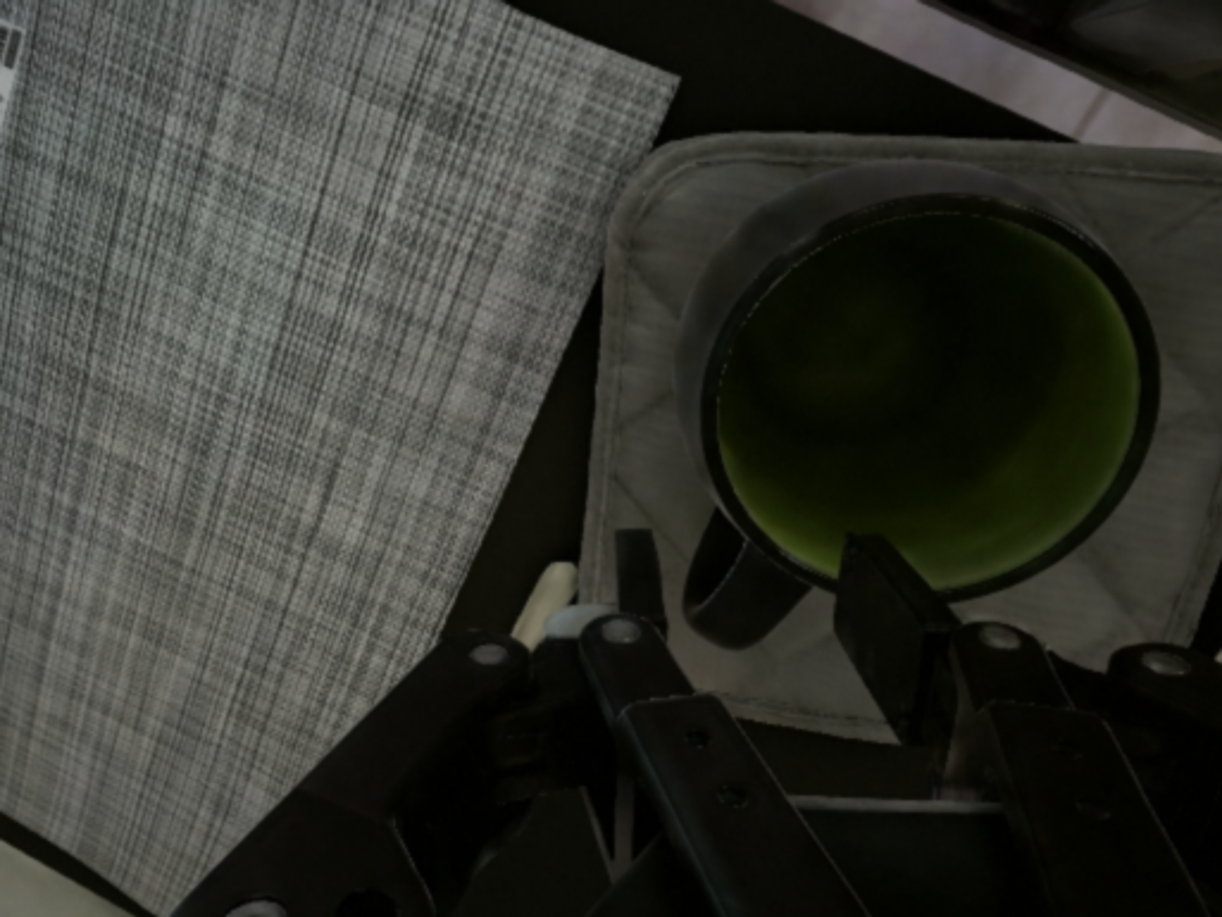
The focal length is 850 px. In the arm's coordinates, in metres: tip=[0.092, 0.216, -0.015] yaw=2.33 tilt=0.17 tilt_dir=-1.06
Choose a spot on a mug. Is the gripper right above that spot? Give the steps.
Mug: at (984, 470)
Spot straight below the gripper: (740, 525)
Error right in the image ≈ 0.069 m
Error up in the image ≈ -0.005 m (measured in the arm's xy plane; from this camera angle, the point appears above the landing spot)
Image right, in the arm's axes = (cos(yaw), sin(yaw)) = (cos(2.33), sin(2.33)) = (-0.688, 0.725)
Image up, in the arm's axes = (-sin(yaw), cos(yaw)) = (-0.725, -0.688)
Move = error right · image right + error up · image up = 0.069 · (-0.688, 0.725) + (-0.005) · (-0.725, -0.688) = (-0.044, 0.053) m
New position = tip + move = (0.092, 0.216) + (-0.044, 0.053) = (0.048, 0.269) m
Length of the move = √((-0.044)² + 0.053²) = 0.069 m
Lined up (within 0.02 m)? 0.069 ≥ 0.02, so no
